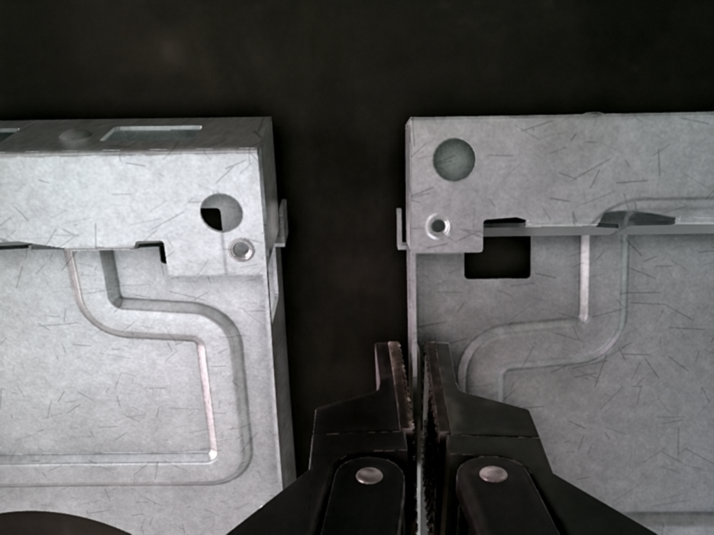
Ranking the surface at [53, 477] and the surface at [625, 229] by depth, the farther comes out as the surface at [53, 477].
The surface at [133, 449] sits 19 centimetres from the camera.
The distance separating the surface at [53, 477] and the surface at [599, 78] is roughly 16 centimetres.
In this image, the depth of the surface at [443, 493] is roughly 13 centimetres.
The depth of the surface at [353, 128] is 16 centimetres.
The surface at [599, 78] is at a depth of 16 centimetres.
Measured from the camera, the surface at [397, 265] is 17 centimetres away.
